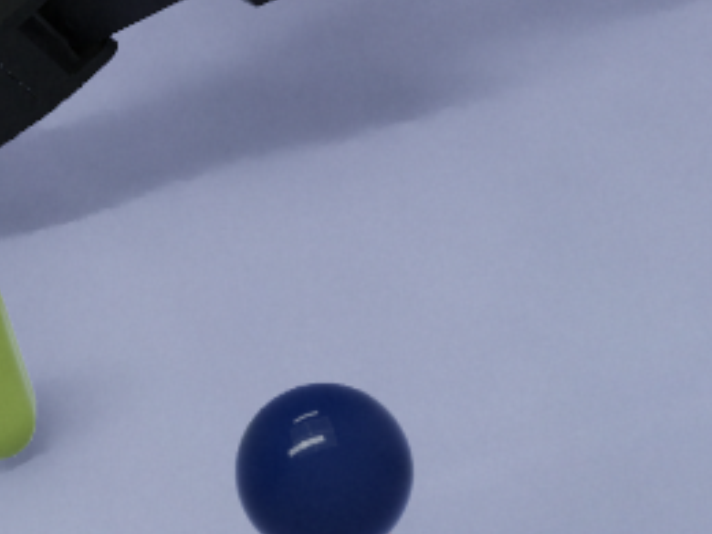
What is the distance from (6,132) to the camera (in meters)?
0.759

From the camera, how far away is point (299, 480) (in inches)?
24.18

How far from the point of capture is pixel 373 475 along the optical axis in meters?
0.616

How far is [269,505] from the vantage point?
0.618 meters

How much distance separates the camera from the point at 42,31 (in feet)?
2.453

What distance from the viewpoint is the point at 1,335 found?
0.713 m

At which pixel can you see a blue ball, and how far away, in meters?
(327, 461), 0.614 meters

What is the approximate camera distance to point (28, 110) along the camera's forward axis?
2.478 feet
